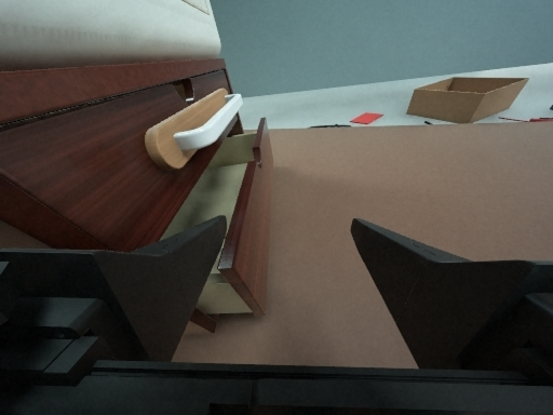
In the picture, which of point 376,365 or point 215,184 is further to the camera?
point 215,184

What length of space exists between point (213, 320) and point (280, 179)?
0.27m

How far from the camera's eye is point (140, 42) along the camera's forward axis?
0.11 meters

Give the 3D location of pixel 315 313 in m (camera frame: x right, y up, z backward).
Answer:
(0.040, -0.108, -0.169)

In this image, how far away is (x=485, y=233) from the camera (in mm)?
202

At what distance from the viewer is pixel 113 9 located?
0.302 feet

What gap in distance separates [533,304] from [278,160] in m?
0.42

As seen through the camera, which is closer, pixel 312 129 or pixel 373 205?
pixel 373 205

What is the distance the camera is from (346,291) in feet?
0.59

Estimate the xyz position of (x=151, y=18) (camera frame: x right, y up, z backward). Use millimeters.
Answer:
(-90, 136, -119)

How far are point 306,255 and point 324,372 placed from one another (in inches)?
7.20

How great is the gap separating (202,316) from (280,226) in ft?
0.49

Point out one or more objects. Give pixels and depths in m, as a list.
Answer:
- carton [432, 97]: 0.477 m

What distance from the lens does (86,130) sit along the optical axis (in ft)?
0.27

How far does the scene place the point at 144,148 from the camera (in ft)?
0.37

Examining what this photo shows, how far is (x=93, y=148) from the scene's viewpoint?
8.3 centimetres

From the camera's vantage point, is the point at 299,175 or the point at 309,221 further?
the point at 299,175

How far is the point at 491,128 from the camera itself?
15.00 inches
